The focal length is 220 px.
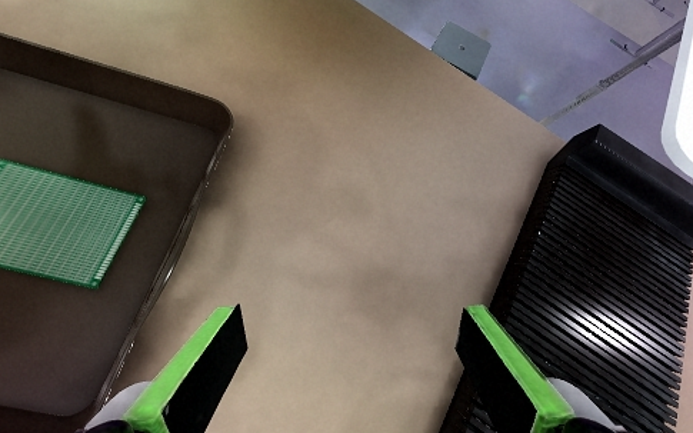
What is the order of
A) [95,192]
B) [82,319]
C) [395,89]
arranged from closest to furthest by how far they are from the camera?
[82,319] → [95,192] → [395,89]

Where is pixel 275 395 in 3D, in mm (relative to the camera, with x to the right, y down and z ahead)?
(-57, 145, 180)

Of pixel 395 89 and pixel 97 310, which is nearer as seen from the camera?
pixel 97 310

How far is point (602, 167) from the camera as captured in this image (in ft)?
0.784

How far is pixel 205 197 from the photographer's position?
0.691 ft

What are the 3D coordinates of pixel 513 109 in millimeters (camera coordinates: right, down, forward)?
(231, -148, 288)

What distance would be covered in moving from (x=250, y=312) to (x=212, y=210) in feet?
0.329

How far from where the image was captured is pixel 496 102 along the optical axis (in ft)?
0.943

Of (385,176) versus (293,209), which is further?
(385,176)

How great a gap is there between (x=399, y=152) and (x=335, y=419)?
26.1cm

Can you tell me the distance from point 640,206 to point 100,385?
1.795ft

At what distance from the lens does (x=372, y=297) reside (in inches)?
8.15

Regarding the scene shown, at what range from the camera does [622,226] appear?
9.15 inches

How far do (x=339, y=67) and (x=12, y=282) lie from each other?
0.355 meters

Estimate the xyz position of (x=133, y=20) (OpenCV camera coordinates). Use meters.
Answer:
(-0.237, -0.220, 0.247)

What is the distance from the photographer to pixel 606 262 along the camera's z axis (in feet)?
0.719

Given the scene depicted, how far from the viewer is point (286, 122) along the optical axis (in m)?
0.241

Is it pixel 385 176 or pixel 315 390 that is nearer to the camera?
pixel 315 390

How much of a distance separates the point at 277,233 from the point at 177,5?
0.303m

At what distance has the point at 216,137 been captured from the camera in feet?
0.730

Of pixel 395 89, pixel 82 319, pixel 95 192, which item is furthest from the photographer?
pixel 395 89

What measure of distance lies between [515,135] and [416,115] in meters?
0.137

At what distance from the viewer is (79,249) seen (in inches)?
7.22
